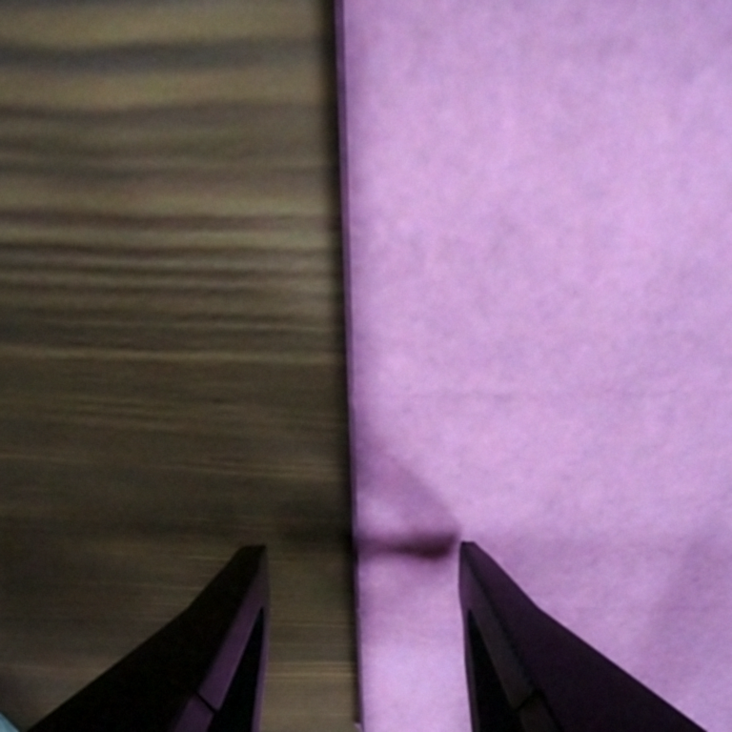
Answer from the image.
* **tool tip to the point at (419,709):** 89 millimeters
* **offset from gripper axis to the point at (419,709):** 18 millimeters right / 82 millimeters down
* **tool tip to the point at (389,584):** 19 millimeters
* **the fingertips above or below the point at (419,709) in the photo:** above
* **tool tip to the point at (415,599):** 28 millimeters
